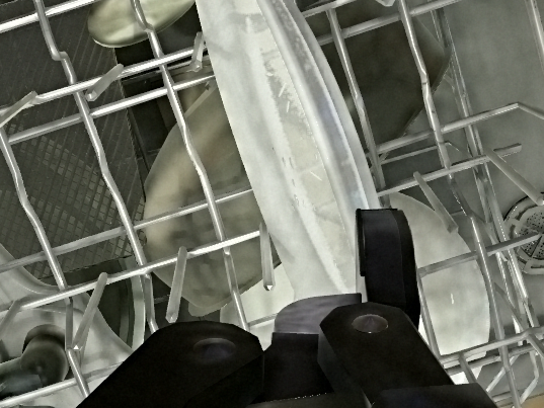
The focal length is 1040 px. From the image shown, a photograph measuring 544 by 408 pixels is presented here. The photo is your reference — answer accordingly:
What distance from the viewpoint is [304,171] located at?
40.7cm

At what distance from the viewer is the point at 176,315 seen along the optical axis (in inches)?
16.43

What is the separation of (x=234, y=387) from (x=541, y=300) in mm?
854

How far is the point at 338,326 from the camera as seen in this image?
0.410 feet

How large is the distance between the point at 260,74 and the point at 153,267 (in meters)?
0.123

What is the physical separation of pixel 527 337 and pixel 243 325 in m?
0.136

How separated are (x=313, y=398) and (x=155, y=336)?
0.066ft

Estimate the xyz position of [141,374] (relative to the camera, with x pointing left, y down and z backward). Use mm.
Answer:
(14, 19, -115)

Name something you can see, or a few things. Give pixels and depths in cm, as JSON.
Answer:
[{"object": "white plate", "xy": [290, 124], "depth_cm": 40.0}]

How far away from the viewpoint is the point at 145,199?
0.667 metres

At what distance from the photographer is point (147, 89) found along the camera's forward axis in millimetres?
897

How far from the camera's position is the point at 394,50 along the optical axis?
62.1 centimetres

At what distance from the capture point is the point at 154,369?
0.381 feet

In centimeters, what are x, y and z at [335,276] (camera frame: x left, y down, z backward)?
(-2.6, 3.0, -42.3)

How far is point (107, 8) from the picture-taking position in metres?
0.625
